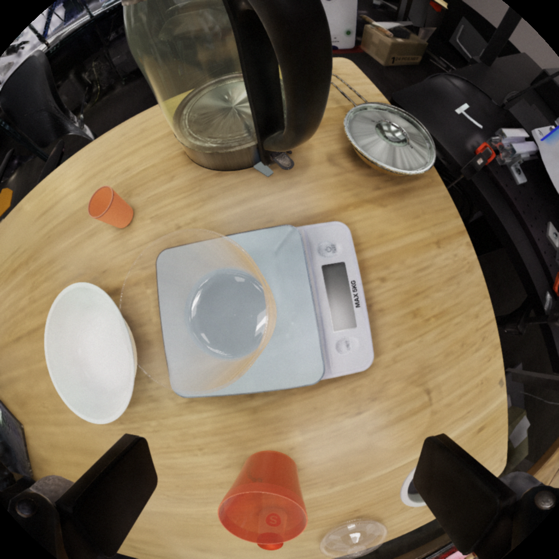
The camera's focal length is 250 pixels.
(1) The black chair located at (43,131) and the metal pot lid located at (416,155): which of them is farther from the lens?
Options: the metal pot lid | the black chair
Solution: the black chair
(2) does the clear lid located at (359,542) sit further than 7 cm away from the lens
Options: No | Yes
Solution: Yes
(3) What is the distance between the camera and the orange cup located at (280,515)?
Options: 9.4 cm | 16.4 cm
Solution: 16.4 cm
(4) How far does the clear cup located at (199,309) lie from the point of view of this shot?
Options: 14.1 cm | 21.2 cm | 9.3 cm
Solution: 21.2 cm
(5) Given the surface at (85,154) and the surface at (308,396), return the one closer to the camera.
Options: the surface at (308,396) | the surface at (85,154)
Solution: the surface at (308,396)
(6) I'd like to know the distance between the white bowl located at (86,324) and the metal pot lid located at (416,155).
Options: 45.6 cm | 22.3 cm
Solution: 45.6 cm
